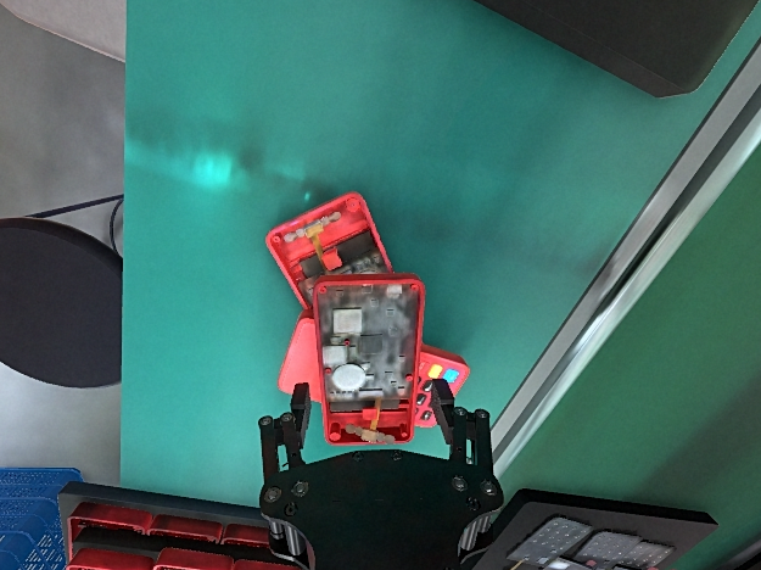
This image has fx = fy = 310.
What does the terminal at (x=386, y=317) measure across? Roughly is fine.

0.06 m.

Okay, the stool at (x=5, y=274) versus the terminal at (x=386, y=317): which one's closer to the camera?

The terminal.

